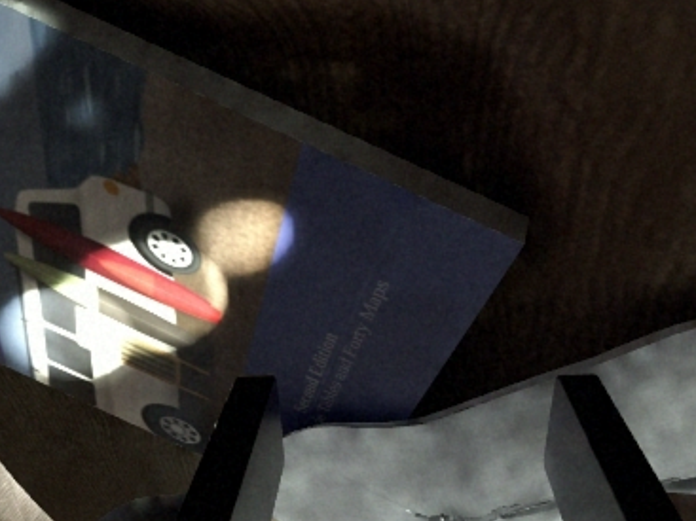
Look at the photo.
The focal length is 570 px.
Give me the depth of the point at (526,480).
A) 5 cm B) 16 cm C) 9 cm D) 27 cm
B
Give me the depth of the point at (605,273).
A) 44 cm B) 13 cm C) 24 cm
B
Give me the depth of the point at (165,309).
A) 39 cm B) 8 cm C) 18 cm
C
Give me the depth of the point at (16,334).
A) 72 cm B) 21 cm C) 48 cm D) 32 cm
B
